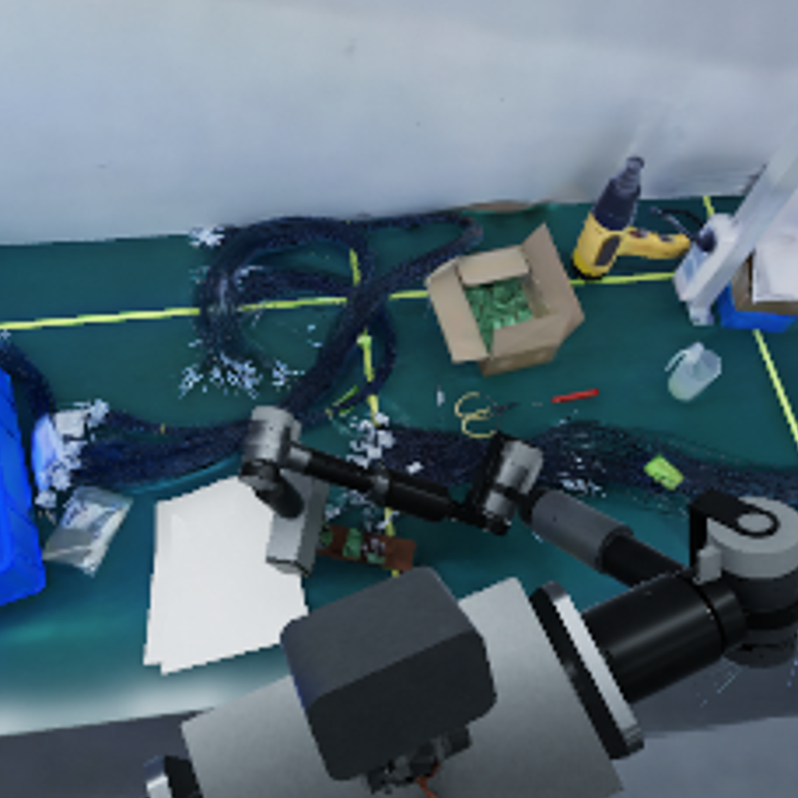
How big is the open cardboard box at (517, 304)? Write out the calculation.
True span: about 23.2 cm
Edge pixels: (444, 333), (570, 284)
Span in pixels = sqrt((570 - 444)^2 + (333 - 284)^2) = 135 px
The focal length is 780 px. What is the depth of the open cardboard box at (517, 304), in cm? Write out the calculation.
Distance from the camera = focal length * true span / span in pixels = 780 * 23.2 / 135 = 134.0 cm
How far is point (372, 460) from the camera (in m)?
1.295
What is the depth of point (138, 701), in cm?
113.0
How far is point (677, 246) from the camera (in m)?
1.437
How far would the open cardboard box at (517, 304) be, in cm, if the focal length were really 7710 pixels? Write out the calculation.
Distance from the camera = focal length * true span / span in pixels = 7710 * 23.2 / 135 = 1325.0 cm
